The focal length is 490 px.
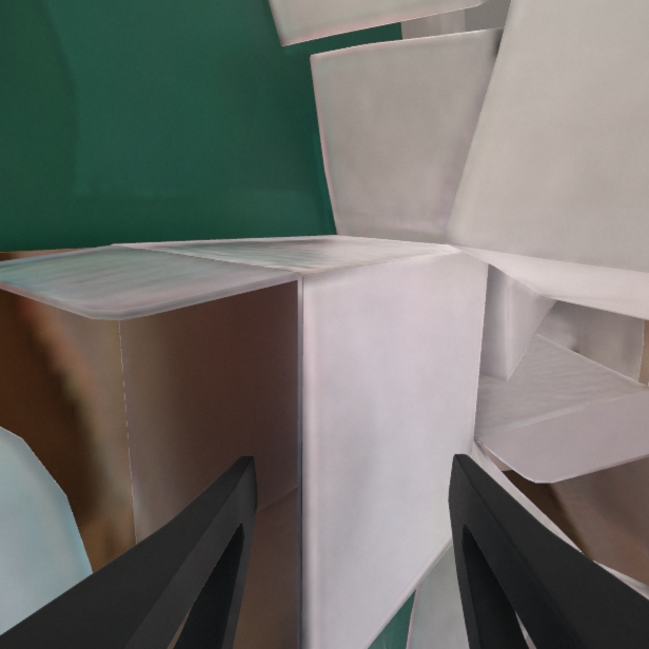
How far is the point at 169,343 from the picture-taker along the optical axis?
15.4 cm

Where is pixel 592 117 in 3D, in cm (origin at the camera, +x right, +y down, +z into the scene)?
(5.8, -4.5, 10.6)

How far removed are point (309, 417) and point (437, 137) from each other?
0.101 metres

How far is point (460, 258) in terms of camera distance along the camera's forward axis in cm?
15.2

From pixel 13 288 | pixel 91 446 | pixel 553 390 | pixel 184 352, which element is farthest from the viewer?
pixel 553 390

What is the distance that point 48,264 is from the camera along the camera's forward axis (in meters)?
0.107

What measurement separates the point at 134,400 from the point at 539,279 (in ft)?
0.440

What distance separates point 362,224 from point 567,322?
160 mm

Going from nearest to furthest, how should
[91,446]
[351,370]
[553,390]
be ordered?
1. [351,370]
2. [91,446]
3. [553,390]

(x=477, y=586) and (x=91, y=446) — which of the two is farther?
(x=91, y=446)

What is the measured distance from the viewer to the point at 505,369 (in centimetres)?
20.2

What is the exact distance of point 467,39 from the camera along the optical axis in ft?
0.432

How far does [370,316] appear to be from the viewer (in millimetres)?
116

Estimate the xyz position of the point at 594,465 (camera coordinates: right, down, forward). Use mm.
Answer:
(88, 46, 159)

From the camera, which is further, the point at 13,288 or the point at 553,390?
the point at 553,390

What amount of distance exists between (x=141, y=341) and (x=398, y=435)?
0.080 meters

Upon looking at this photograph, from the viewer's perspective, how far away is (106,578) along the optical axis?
67mm

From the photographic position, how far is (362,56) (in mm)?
153

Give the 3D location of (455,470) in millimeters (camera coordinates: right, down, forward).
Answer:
(29, 32, 108)

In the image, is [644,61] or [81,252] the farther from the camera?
[81,252]

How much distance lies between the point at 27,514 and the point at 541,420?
16.9cm

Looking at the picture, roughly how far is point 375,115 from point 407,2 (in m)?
0.032

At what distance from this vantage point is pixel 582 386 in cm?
20.1
